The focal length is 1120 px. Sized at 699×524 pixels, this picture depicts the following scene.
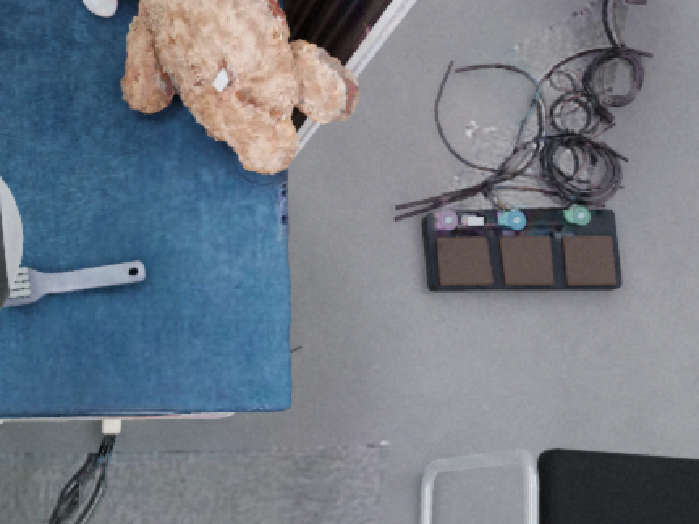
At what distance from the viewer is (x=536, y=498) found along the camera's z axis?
1.578 metres

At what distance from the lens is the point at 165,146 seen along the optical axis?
1255 millimetres

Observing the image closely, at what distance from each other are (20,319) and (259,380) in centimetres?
26.3

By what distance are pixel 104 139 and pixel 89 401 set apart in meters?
0.290

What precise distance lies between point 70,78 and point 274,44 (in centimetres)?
23.8

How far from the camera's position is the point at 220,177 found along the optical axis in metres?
1.265

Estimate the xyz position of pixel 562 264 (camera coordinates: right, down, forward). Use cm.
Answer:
(40.8, 0.5, 214.7)

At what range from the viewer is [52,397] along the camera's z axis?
116.1 centimetres

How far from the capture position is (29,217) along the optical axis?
3.919ft

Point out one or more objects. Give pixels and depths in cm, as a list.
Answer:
- light grey brush [31, 282]: 116.7 cm
- flat black box [465, 251]: 208.3 cm
- brown teddy bear [243, 39]: 116.4 cm

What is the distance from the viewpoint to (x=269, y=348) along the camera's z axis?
1239mm

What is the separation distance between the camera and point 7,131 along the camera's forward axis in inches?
47.53

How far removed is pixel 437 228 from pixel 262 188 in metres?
0.854

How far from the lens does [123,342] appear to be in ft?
3.919

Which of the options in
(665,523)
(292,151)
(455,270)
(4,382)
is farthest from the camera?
(455,270)

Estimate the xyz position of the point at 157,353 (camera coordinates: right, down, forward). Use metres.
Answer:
(-0.206, 0.098, 1.202)

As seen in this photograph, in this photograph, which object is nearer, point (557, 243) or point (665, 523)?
point (665, 523)

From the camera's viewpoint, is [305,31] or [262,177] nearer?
[262,177]
